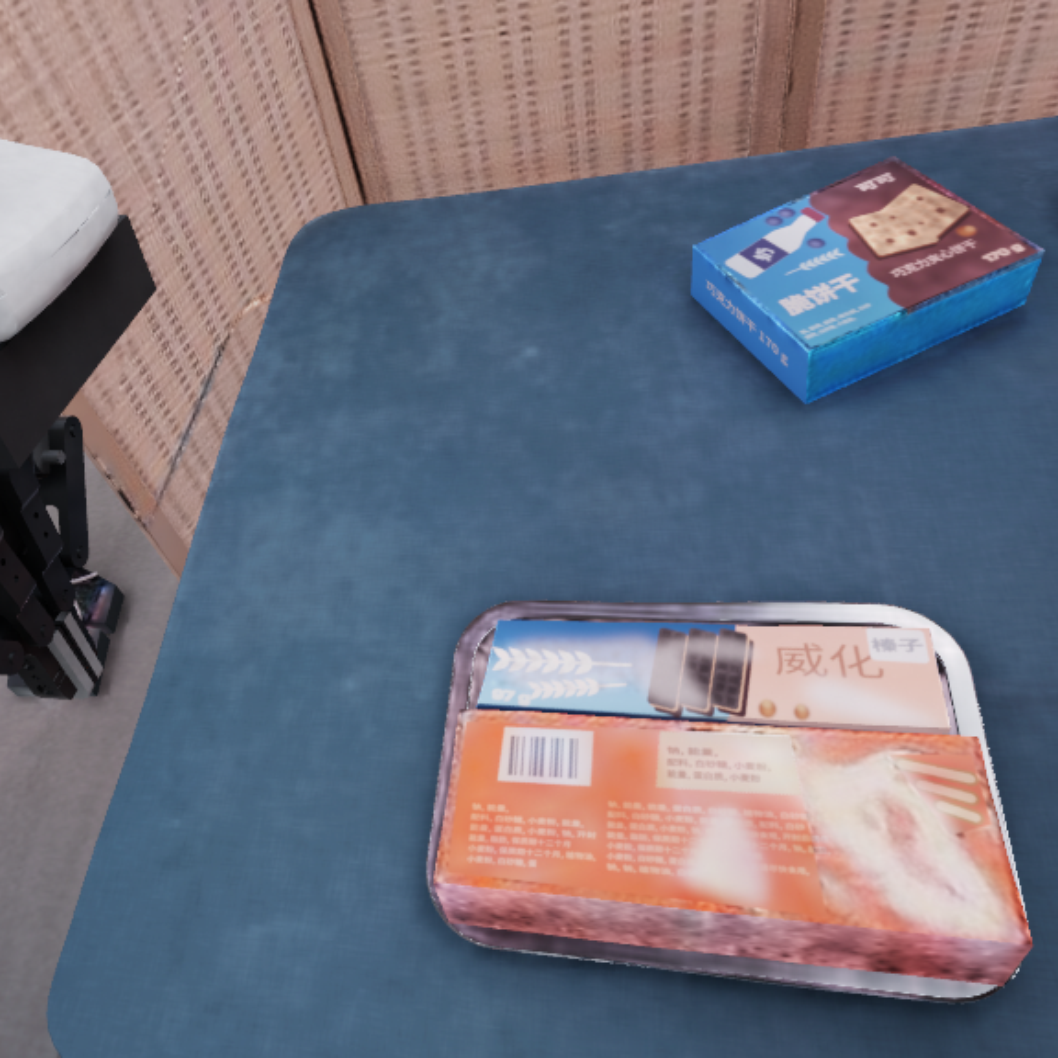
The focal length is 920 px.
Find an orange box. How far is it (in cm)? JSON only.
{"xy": [652, 810], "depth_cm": 39.5}
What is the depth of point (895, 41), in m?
0.956
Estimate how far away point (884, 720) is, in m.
0.405
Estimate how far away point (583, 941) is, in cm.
40.7
